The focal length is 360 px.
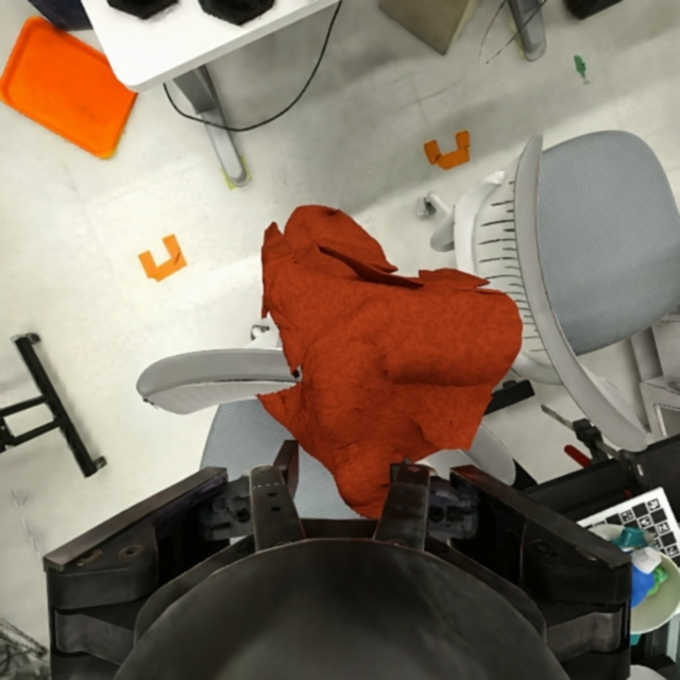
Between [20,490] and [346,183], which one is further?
[20,490]

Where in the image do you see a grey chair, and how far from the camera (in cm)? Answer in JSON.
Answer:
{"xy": [595, 249], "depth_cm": 82.9}

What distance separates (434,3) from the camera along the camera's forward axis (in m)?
1.05

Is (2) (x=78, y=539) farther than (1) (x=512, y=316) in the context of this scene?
No

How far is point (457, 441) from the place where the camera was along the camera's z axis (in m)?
0.17

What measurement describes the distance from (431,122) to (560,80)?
452mm

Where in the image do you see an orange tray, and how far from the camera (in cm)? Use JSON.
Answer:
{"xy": [57, 99], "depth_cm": 122.9}

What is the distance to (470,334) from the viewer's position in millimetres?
149

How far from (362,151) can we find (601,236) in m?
0.80

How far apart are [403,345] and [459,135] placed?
1.37 m

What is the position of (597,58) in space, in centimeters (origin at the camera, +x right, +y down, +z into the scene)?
(87.1, -95.0, 121.0)

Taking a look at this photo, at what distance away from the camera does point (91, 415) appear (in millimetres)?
1388

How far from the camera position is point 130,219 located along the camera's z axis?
4.253 feet

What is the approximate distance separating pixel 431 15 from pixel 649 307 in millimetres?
1048

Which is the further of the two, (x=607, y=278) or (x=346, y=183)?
(x=346, y=183)

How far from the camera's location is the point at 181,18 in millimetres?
622

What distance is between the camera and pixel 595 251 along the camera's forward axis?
2.723ft

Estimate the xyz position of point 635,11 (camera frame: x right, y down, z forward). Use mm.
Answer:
(985, -1094, 1190)

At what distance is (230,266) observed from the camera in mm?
1311

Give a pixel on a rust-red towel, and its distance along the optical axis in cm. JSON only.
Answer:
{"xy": [346, 410], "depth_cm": 13.3}
